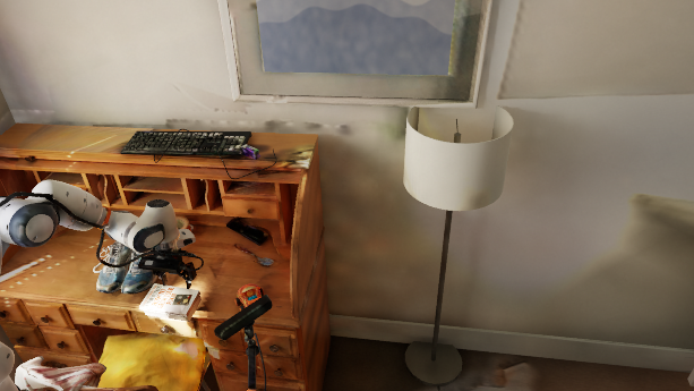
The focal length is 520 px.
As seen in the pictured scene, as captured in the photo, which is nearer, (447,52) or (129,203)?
(447,52)

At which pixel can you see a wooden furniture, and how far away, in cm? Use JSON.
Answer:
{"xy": [96, 316], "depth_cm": 186.4}

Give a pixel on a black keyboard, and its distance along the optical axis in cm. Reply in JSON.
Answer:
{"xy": [150, 146], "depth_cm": 181.5}

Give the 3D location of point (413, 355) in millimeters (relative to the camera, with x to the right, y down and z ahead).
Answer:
(309, 743, 2454)

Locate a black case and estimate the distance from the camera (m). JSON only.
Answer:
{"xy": [253, 234], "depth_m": 2.052}

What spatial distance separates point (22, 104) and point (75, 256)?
650mm

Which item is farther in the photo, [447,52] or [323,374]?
[323,374]

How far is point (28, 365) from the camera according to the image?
1.57 m

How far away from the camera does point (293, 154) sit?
1.77 meters

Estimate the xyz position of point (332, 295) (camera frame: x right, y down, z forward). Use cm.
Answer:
(-7.0, 46.4, 243.3)

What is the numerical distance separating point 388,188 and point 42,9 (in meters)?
1.41

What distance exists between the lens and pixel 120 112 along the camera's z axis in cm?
198.5

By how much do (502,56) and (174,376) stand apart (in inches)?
61.05

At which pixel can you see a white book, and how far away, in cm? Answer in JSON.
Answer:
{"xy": [168, 297], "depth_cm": 176.2}

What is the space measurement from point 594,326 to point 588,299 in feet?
0.57

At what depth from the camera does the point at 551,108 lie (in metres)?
1.76

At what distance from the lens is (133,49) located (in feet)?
5.97

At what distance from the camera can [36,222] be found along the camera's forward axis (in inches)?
46.36

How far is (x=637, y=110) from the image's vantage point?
67.89 inches

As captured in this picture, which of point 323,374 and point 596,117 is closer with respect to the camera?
point 596,117

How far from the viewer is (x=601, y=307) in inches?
88.66
